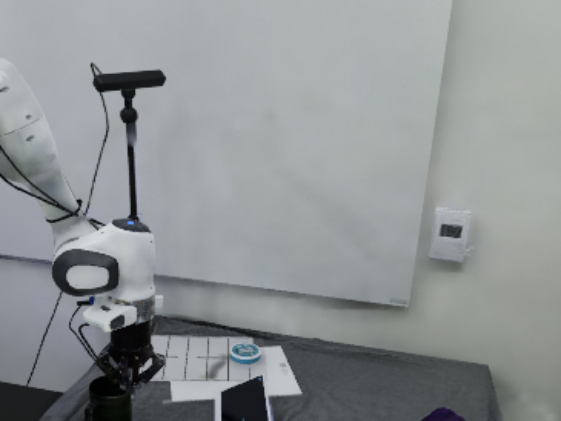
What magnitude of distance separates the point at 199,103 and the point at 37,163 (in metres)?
0.616

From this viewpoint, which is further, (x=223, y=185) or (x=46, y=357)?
(x=46, y=357)

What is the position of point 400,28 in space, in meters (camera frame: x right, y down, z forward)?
(0.251, -0.384, 1.456)

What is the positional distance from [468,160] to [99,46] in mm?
904

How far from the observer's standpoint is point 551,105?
1463mm

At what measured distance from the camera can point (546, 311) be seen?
1.584m

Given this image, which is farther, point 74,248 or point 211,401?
point 211,401

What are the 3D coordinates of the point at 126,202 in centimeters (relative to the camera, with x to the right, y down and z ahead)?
(-40.0, -2.0, 168.6)

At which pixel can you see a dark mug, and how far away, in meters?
[103, 411], 1.186 meters

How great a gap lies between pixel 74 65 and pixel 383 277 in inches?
36.12

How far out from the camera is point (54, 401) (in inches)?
53.54

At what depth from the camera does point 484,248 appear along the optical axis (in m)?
1.570

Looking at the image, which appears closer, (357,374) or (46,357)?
(357,374)

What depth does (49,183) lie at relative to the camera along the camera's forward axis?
1.128 m

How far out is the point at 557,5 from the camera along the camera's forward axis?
141.1 centimetres

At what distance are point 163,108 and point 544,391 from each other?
3.809ft

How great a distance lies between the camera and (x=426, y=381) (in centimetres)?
155.0

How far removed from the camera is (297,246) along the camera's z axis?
5.359ft
